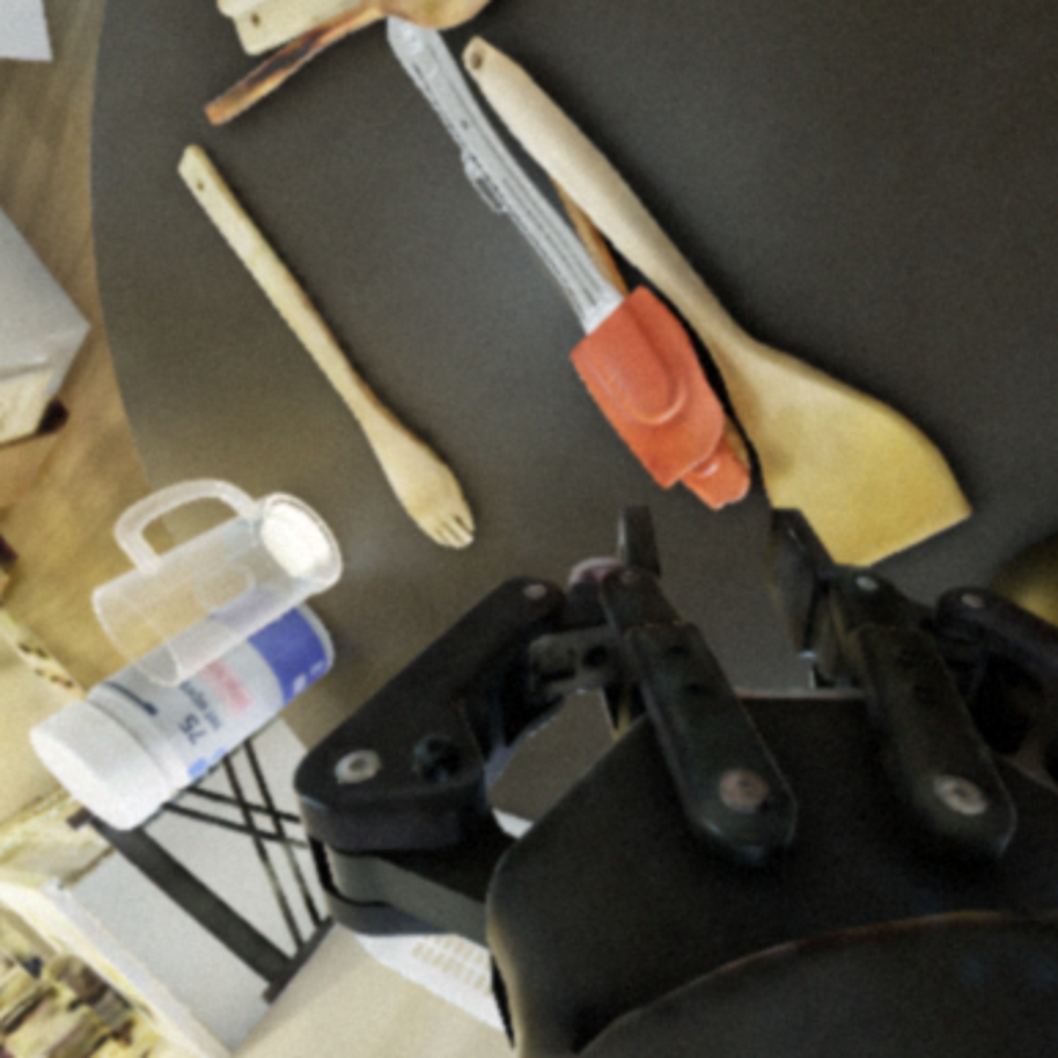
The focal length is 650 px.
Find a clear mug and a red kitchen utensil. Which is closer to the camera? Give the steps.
Clear mug: at (229, 603), depth ≈ 47.5 cm
Red kitchen utensil: at (647, 375), depth ≈ 31.2 cm
Depths: 31.2 < 47.5
Answer: red kitchen utensil
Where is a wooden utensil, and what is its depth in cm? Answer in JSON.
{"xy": [814, 452], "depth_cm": 32.1}
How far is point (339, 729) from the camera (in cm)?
8.8
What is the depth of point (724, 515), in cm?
37.0
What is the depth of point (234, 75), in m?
0.371
